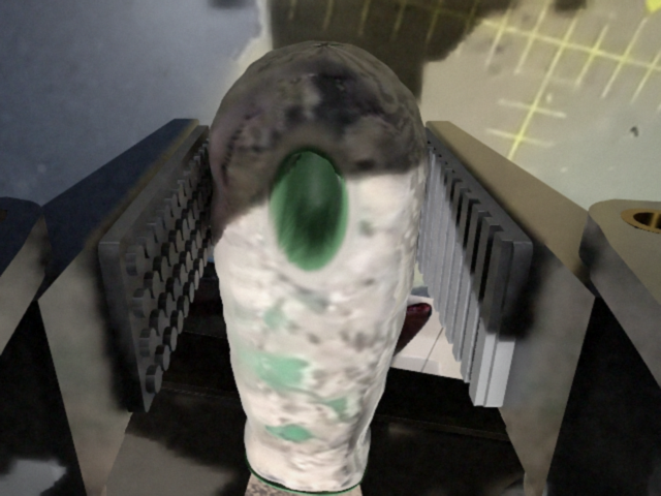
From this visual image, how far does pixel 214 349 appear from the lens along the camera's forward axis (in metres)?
0.23

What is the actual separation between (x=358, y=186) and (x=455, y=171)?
0.046 feet

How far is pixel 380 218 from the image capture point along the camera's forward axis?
8.3 cm

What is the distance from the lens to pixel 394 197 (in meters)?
0.08

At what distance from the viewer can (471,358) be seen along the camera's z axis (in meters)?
0.07

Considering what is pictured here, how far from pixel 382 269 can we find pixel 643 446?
4.8 centimetres

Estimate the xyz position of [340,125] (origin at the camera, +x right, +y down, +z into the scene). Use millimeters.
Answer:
(1, -17, 74)

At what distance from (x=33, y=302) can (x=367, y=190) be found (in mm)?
50

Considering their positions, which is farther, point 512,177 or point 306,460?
point 306,460

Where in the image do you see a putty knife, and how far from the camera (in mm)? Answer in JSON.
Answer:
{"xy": [300, 192], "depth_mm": 91}

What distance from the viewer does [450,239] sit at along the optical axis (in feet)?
0.24

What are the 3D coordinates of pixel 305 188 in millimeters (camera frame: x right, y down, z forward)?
(-4, -10, 92)

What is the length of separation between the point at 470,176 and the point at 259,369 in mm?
60

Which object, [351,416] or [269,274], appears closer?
[269,274]

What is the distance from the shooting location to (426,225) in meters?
0.09

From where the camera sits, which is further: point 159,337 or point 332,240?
point 332,240

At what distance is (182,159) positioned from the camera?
0.08 meters

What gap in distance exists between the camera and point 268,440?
0.415 ft
